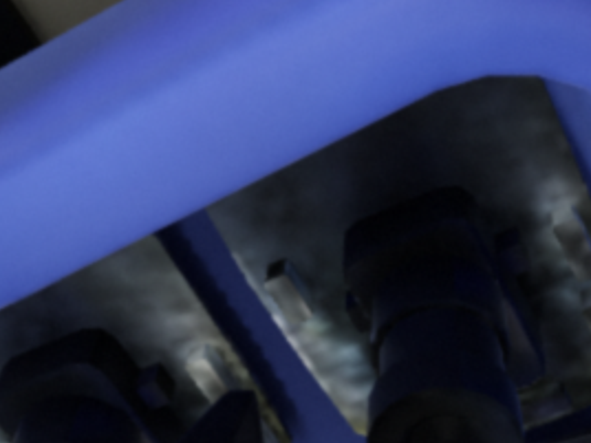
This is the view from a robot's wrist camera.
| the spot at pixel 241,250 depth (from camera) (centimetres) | 14.1 |
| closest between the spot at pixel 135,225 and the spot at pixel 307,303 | spot at pixel 135,225 |
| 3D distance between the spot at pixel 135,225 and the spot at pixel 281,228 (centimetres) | 7.3 |
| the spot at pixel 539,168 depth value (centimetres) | 13.1 |
